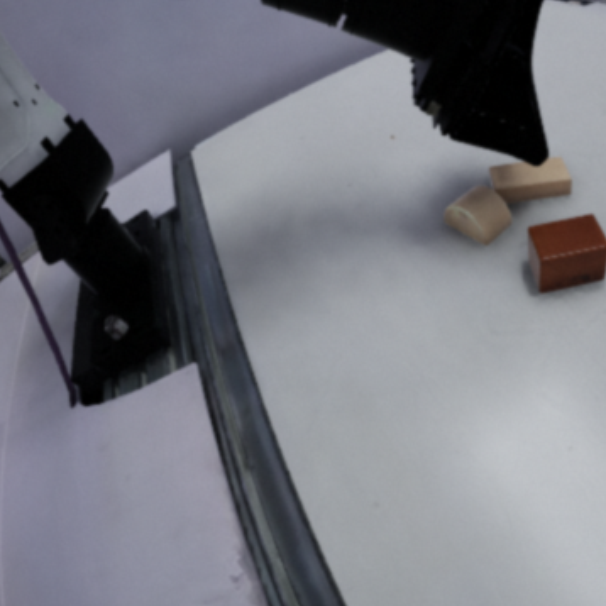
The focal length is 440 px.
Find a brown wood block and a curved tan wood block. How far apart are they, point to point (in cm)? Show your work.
Brown wood block: at (549, 244), depth ~ 23.9 cm
Curved tan wood block: at (495, 215), depth ~ 29.1 cm
Gap in the image plane ~ 2.8 cm
Depth gap = 29.1 - 23.9 = 5.2 cm
Total distance = sqrt(gap in the image plane**2 + depth gap**2) = sqrt(2.8**2 + 5.2**2) = 5.9 cm
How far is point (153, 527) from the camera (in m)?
0.220
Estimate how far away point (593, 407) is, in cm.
19.8
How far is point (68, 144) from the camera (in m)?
0.275
